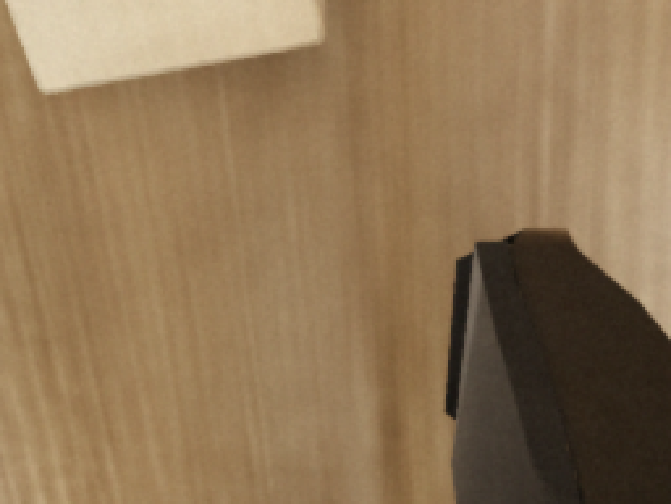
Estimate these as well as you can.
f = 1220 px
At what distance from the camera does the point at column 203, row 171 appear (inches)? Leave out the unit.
6.5
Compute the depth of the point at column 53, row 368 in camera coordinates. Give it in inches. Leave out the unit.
7.3
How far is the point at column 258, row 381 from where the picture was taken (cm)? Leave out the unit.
18.7
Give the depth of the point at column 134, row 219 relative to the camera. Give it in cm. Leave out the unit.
17.0
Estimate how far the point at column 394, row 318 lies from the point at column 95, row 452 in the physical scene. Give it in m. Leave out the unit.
0.054
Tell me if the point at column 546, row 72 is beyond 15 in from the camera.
no
